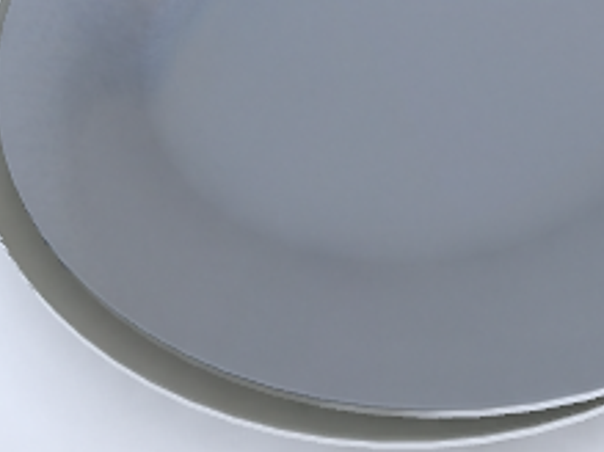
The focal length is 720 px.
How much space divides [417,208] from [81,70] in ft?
0.332

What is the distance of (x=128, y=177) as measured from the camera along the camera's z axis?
7.17 inches

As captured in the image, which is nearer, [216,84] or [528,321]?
[528,321]

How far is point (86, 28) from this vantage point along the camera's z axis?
0.676 ft

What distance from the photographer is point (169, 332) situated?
0.494 feet

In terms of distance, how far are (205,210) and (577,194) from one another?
0.088 meters

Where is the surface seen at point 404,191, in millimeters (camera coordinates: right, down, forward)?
(24, -9, 182)

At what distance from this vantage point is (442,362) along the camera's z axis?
145 millimetres

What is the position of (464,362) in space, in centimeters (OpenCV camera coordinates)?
(3.0, 2.6, 14.5)

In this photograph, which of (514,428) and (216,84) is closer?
(514,428)

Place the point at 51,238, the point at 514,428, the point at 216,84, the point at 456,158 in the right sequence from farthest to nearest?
1. the point at 216,84
2. the point at 456,158
3. the point at 51,238
4. the point at 514,428

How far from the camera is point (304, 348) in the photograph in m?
0.149

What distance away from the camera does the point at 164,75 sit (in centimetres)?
20.8

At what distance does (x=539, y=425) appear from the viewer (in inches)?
5.68

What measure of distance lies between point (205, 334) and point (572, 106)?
10.8cm

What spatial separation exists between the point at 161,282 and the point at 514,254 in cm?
7.9

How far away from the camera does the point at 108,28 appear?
20.9 cm
